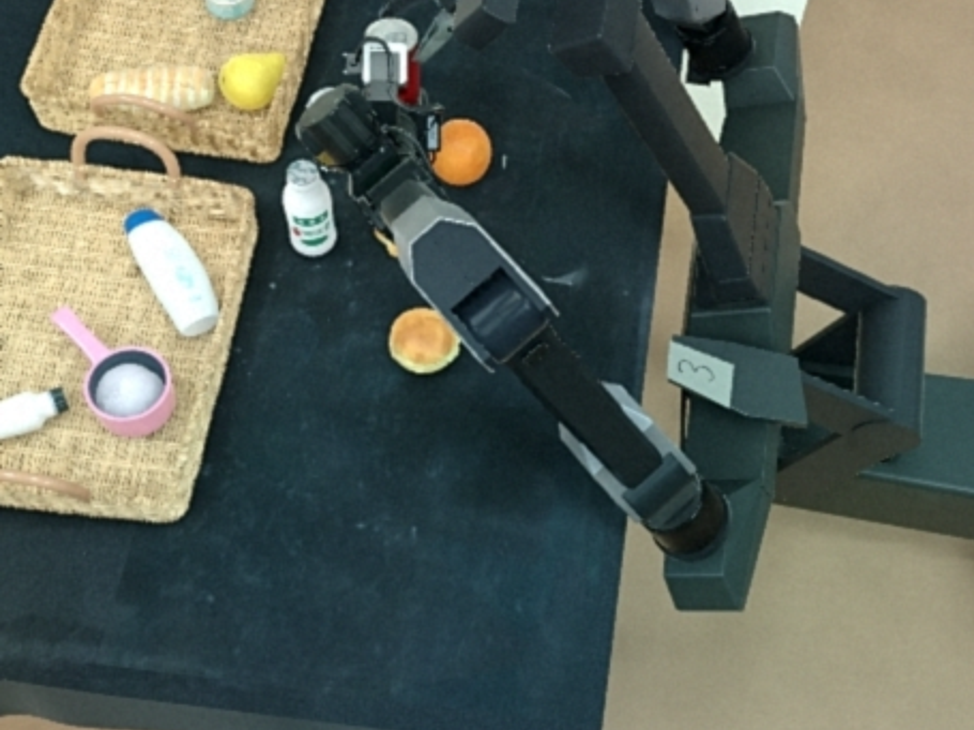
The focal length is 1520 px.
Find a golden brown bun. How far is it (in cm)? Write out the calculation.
Position in the image: (407, 341)
Opposite edges: (399, 317), (443, 367)
Span in pixels = √((443 − 399)² + (367 − 317)²) = 67 px
Physical span ≈ 7.2 cm
Distance from the camera = focal length × physical span / span in pixels = 1520 × 7.2 / 67 = 163.3 cm
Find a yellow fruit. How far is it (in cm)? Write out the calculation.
Position in the image: (257, 82)
Opposite edges: (252, 54), (252, 109)
Span in pixels = 109 − 54 = 55 px
Physical span ≈ 6.4 cm
Distance from the camera = focal length × physical span / span in pixels = 1520 × 6.4 / 55 = 176.9 cm
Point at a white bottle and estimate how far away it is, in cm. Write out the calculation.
Position in the image: (180, 264)
Opposite edges: (150, 282), (196, 255)
Span in pixels = √((196 − 150)² + (282 − 255)²) = 53 px
Physical span ≈ 5.6 cm
Distance from the camera = focal length × physical span / span in pixels = 1520 × 5.6 / 53 = 160.6 cm
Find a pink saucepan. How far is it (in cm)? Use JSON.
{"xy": [165, 405], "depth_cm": 156.0}
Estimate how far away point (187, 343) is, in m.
1.64
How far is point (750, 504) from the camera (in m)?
1.66
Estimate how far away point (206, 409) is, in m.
1.58
